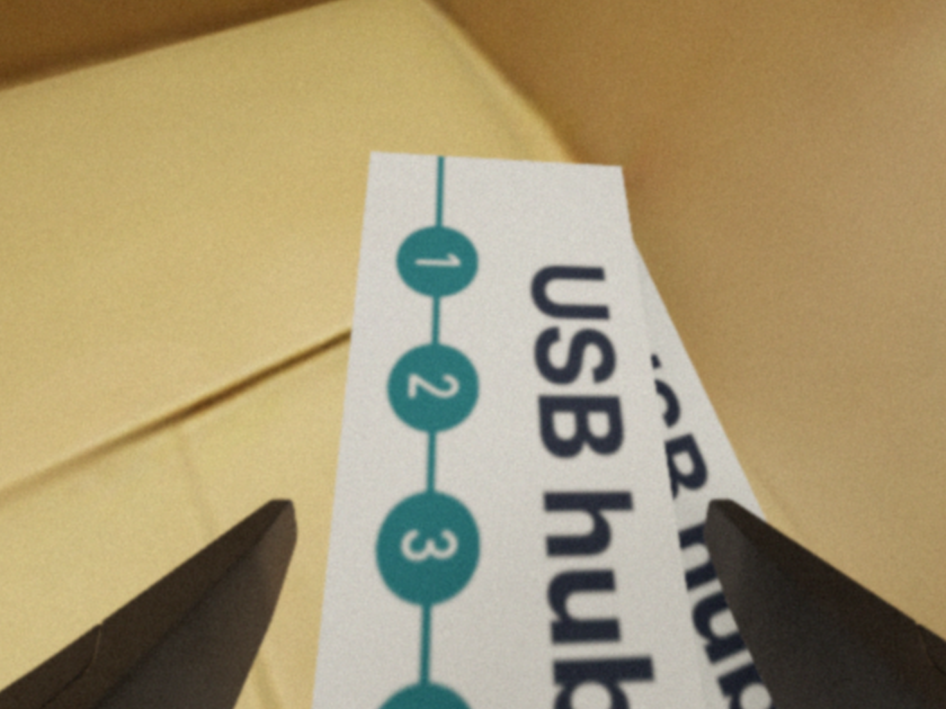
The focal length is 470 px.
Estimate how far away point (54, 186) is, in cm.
17.2
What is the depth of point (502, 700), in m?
0.082
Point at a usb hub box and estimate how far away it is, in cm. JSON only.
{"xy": [499, 546], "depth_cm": 9.1}
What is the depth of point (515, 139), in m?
0.203
